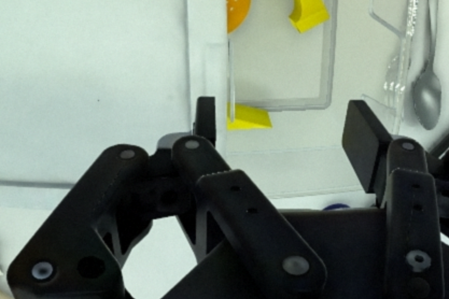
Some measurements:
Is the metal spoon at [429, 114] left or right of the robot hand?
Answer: Right
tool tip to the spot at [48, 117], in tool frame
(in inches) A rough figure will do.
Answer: 6 inches to the left, then 2 inches down, then 4 inches forward
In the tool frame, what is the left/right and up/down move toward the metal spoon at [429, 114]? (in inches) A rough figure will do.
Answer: 8 inches to the right, then 4 inches down
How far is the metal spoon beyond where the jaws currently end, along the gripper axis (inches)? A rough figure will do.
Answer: Approximately 8 inches
